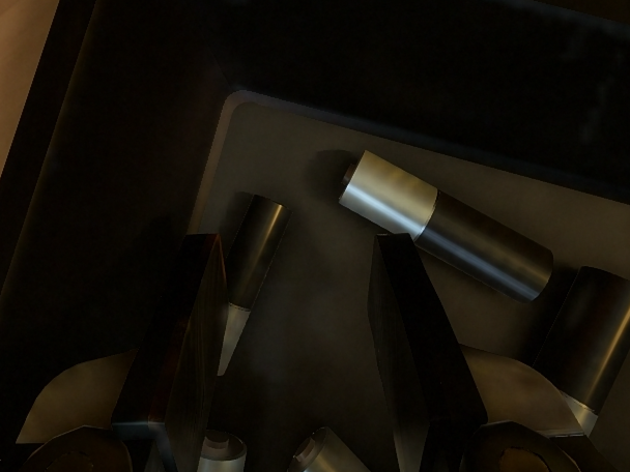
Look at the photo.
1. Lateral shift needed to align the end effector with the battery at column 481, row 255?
Right 1.6 inches
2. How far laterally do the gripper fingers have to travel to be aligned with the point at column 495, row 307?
Right 2.0 inches
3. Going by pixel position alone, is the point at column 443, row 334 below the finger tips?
Yes
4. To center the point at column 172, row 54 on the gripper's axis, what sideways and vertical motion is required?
Left 1.0 inches, up 1.5 inches
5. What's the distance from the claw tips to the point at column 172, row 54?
2.0 inches
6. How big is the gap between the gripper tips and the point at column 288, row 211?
0.7 inches
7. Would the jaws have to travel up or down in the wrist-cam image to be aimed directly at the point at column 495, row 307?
Down
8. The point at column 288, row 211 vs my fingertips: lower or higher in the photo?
Higher
